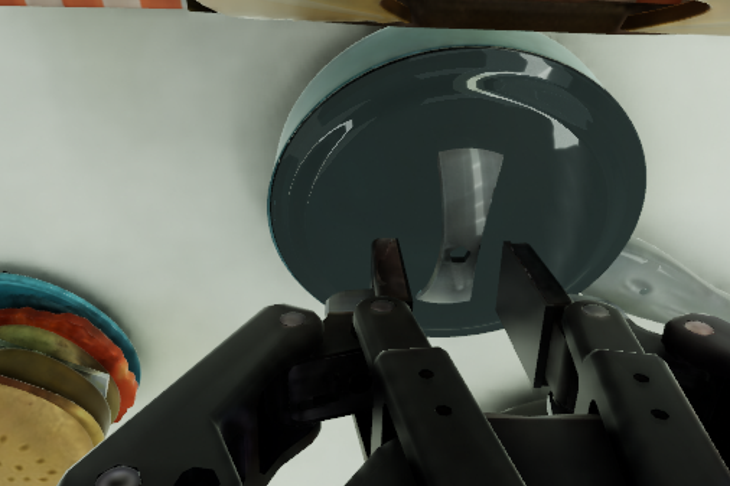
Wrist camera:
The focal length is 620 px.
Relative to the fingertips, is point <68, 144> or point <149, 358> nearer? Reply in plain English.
Looks like point <68, 144>.
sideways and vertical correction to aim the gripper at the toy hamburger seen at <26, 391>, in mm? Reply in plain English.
146 millimeters to the left and 66 millimeters down, then it's aligned.
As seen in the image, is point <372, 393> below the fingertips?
Yes.
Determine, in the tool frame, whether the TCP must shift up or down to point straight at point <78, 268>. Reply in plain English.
For pointing at point <78, 268>, the required vertical shift in the end effector's frame is down.
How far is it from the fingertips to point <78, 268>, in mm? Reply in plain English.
Roughly 157 millimeters.
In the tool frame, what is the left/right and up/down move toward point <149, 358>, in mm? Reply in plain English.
The alignment correction needed for point <149, 358> in the tool frame is 118 millimeters to the left and 87 millimeters down.
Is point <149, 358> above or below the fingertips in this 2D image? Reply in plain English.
In the 2D image, point <149, 358> is below the fingertips.
